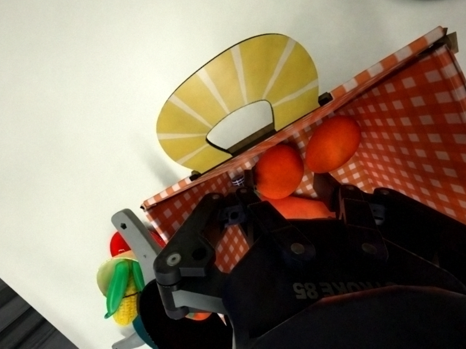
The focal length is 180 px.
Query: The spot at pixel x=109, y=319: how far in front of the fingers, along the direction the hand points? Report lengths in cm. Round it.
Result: Roughly 6 centimeters.
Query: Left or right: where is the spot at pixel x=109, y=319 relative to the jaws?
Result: My answer: left.
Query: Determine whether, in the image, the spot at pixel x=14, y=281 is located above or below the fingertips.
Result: In the image, the spot at pixel x=14, y=281 is below the fingertips.
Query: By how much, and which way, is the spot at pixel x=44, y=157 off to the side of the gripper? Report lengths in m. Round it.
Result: Close to 0.31 meters to the left.
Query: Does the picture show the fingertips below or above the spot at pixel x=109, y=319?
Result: The fingertips appear above the spot at pixel x=109, y=319 in the picture.
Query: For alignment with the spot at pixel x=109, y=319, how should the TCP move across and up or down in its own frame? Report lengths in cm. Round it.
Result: It's 28 centimeters to the left and 32 centimeters down in the gripper's frame.
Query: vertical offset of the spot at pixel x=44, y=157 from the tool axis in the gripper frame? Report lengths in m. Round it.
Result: Shift 0.01 meters down.
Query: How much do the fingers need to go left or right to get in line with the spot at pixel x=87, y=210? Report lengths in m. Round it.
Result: That's 0.27 meters to the left.
